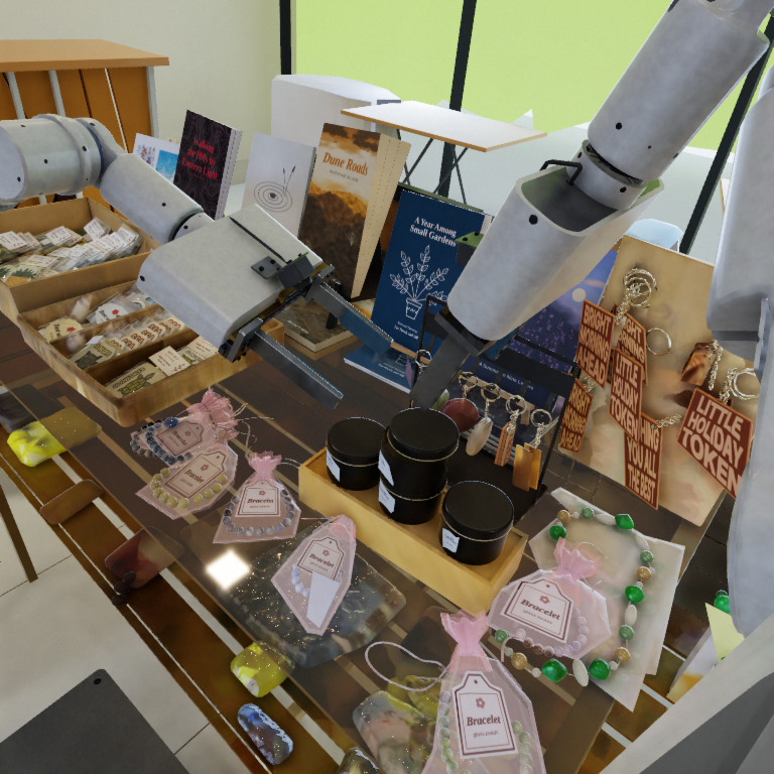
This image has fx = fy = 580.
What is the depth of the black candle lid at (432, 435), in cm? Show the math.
Actual span ≈ 6.5 cm
Edge pixels: (388, 432), (458, 438)
Apparent span = sqrt((458 - 388)^2 + (438 - 432)^2) = 70 px
Distance from the camera = focal length * actual span / apparent span = 580 * 6.5 / 70 = 53.9 cm
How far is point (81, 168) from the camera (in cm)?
50.0
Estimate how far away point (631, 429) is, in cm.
64.4
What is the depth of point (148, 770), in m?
0.897
